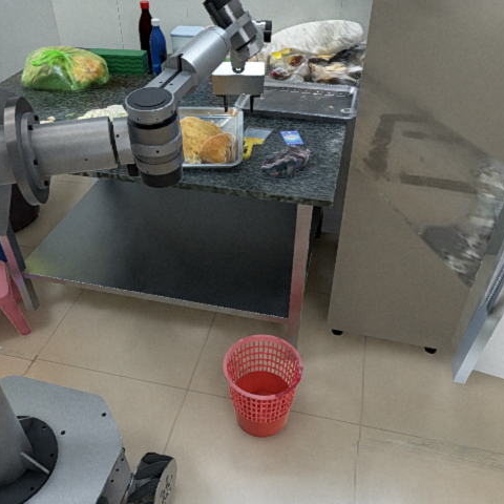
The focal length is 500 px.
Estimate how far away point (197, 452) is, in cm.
157.2
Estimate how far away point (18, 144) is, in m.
0.71
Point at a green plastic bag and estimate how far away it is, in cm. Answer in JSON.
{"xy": [55, 64], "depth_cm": 175.0}
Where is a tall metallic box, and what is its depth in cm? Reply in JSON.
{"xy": [417, 192], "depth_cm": 142.0}
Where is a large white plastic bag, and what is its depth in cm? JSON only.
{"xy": [336, 37], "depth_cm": 175.4}
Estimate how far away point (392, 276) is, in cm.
162.6
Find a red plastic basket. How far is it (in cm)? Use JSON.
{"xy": [261, 393], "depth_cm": 173.5}
